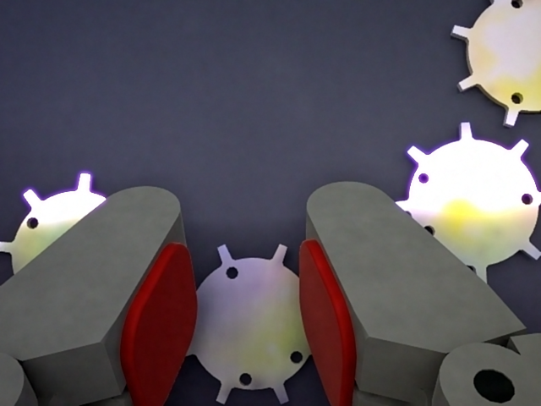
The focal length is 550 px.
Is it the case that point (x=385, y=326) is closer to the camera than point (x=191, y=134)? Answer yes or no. yes
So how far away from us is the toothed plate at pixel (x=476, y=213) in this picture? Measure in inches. 5.9 inches
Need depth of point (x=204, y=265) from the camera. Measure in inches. 6.0 inches
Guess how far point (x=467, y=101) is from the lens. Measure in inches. 6.2 inches
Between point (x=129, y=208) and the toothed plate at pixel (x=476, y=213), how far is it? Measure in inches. 3.6 inches
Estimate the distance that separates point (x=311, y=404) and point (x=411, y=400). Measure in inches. 2.1 inches
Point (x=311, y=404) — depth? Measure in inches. 5.8 inches
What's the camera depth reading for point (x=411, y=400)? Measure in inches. 3.9 inches
